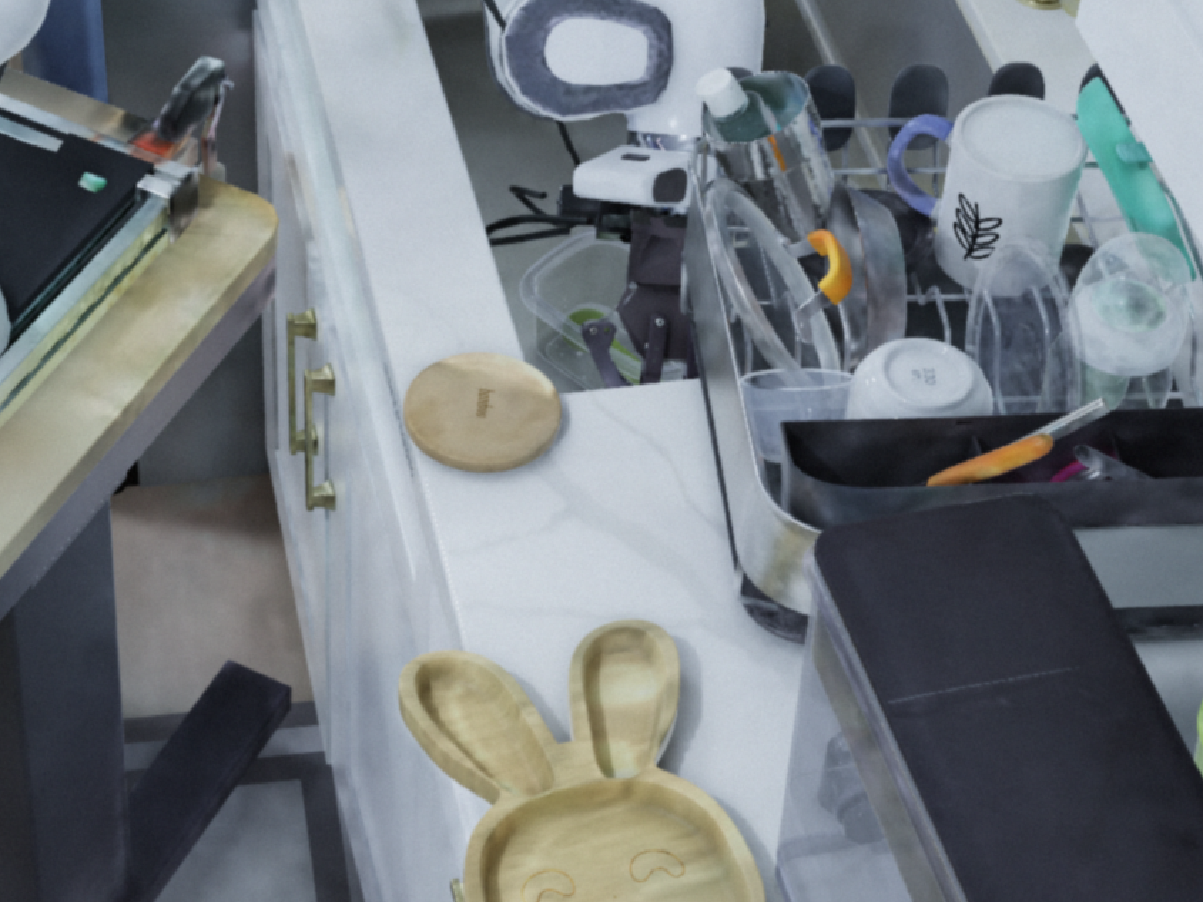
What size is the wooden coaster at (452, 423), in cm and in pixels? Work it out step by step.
Actual span ~ 9.7 cm
Edges: (403, 412), (561, 412)
Apparent span = 561 - 403 = 158 px
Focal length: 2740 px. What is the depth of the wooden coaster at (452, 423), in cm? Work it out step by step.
Distance = focal length * actual span / apparent span = 2740 * 9.7 / 158 = 168.2 cm
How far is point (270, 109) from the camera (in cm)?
232.5
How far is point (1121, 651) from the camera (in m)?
1.24
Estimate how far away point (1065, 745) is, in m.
1.21
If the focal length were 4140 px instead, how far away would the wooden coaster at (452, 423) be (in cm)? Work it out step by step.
Distance = focal length * actual span / apparent span = 4140 * 9.7 / 158 = 254.2 cm
